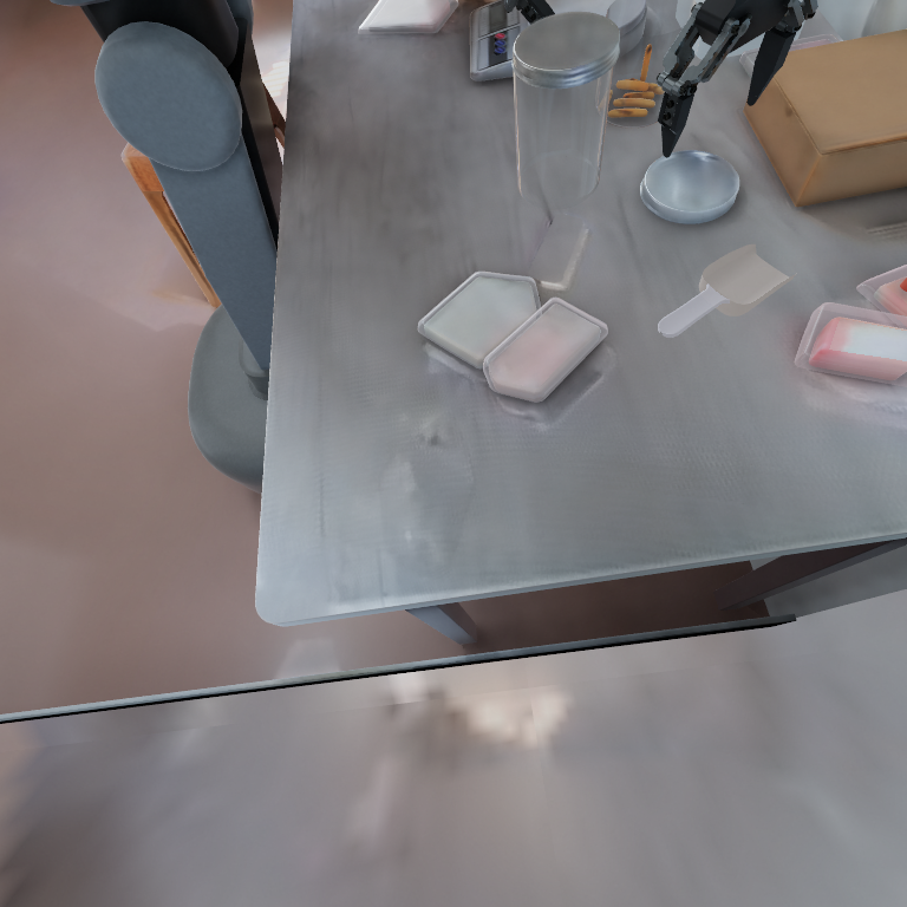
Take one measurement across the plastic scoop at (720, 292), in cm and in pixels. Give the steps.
Physical span ≈ 5.3 cm
Opposite edges: (703, 270), (738, 316)
Apparent span = √((738 - 703)² + (316 - 270)²) = 58 px
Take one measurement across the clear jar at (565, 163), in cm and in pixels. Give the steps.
Physical span ≈ 11.7 cm
Opposite edges: (563, 88), (567, 207)
Apparent span = √((567 - 563)² + (207 - 88)²) = 119 px
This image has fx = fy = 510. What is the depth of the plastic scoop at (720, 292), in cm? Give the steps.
Depth = focal length × physical span / apparent span = 510 × 5.3 / 58 = 46.6 cm
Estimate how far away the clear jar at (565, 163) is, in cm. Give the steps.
Depth = focal length × physical span / apparent span = 510 × 11.7 / 119 = 50.1 cm
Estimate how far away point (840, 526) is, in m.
0.381
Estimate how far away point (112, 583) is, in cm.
125.1
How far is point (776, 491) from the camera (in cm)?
39.8
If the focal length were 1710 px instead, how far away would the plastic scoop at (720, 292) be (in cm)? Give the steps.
Depth = focal length × physical span / apparent span = 1710 × 5.3 / 58 = 156.3 cm
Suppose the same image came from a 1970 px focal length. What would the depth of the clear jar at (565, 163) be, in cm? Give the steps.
Depth = focal length × physical span / apparent span = 1970 × 11.7 / 119 = 193.7 cm
